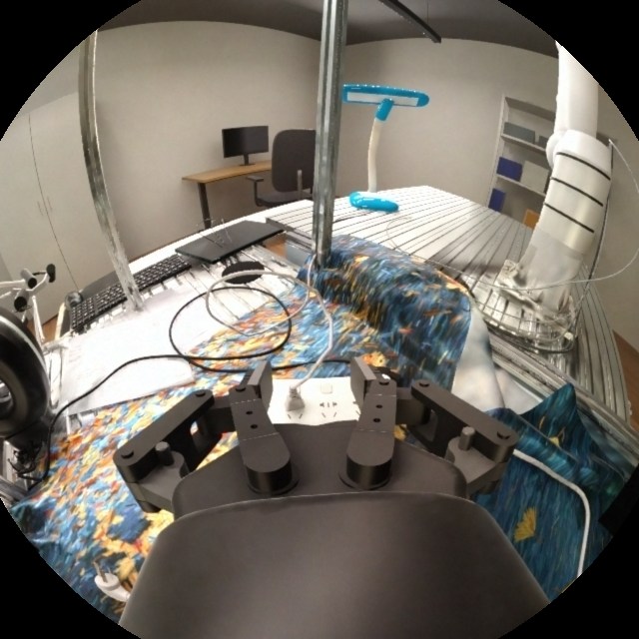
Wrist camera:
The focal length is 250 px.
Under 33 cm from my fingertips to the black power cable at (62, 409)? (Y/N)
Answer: N
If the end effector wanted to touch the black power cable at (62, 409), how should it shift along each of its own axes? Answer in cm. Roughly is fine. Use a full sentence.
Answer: Measured from the fingertips in gripper coordinates, the black power cable at (62, 409) lies 41 cm left, 13 cm down and 9 cm forward.
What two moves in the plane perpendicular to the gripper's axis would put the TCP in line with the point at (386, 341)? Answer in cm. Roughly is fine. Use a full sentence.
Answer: Aligning the claw with the point at (386, 341) in gripper coordinates takes 14 cm right and 5 cm down.
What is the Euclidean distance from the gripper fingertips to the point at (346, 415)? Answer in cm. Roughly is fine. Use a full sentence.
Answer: The point at (346, 415) lies roughly 17 cm from the fingertips.
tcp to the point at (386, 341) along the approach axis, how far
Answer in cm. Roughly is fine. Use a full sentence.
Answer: The fingertips would come level with the point at (386, 341) after a forward move of 25 cm.
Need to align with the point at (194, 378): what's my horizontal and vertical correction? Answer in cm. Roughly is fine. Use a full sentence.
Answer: To line the gripper up with the point at (194, 378), it should move 18 cm left and 9 cm down.
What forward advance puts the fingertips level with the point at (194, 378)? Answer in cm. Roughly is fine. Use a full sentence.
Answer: Counting only the direction the gripper points, the point at (194, 378) is ahead of the jaw tips by 19 cm.
